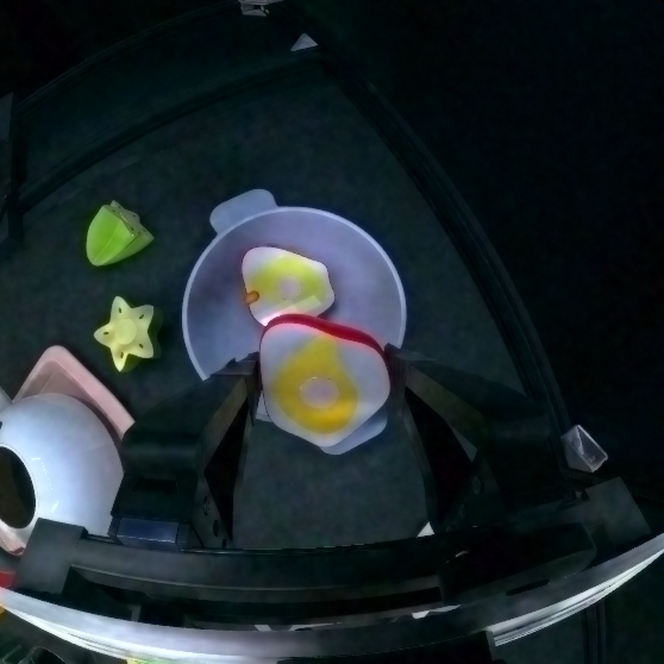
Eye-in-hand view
1. Left/right offset of the light green star with respect to the end effector? Answer in cm.
Left: 11.6 centimeters
